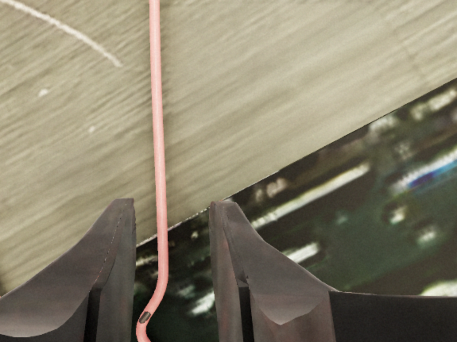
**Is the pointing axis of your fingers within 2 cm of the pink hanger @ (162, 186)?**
no

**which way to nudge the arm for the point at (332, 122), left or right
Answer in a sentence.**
It's right for the point at (332, 122).

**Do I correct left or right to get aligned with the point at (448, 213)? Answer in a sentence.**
The answer is right.

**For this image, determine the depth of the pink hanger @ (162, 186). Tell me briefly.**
18.2 cm or so.

